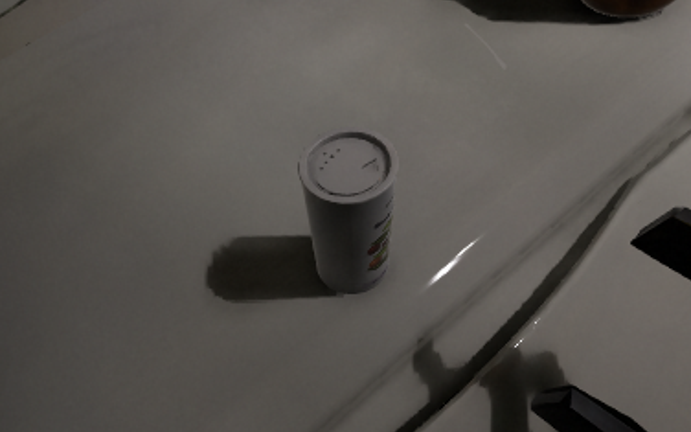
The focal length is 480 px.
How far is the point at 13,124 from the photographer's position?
356 millimetres

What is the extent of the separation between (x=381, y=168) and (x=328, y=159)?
2.3 centimetres

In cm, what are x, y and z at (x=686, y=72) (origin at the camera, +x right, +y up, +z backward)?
(21.2, 9.0, -34.8)

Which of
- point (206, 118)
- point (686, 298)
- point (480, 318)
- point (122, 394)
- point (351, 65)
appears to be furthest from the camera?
point (351, 65)

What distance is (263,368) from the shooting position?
23.9 centimetres

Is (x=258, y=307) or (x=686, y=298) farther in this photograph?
(x=686, y=298)

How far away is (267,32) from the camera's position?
0.40m

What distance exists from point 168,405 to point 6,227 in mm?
183

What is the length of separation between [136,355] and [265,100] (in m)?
0.20

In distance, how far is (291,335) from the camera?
0.25 meters

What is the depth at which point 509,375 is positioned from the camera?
0.840 ft

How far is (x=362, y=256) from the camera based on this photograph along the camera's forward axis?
0.23 m

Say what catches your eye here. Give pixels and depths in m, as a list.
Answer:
- small white can (335, 236): 0.214 m

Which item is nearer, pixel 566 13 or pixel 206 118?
pixel 206 118

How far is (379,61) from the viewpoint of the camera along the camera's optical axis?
0.37m

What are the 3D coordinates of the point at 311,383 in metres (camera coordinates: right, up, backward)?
(-0.019, -0.085, -0.237)

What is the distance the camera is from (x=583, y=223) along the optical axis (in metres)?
0.32

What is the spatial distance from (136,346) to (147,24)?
1.002ft
